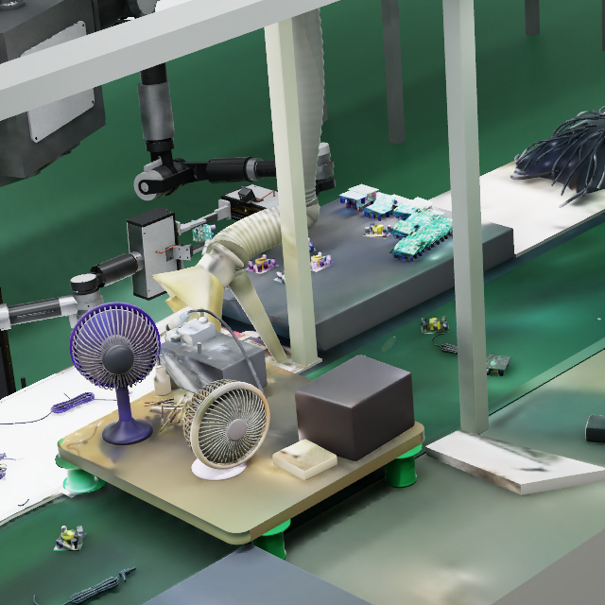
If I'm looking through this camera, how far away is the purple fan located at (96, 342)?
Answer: approximately 3.23 meters
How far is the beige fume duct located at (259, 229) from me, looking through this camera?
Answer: approximately 3.55 meters
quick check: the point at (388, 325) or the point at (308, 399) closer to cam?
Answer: the point at (308, 399)
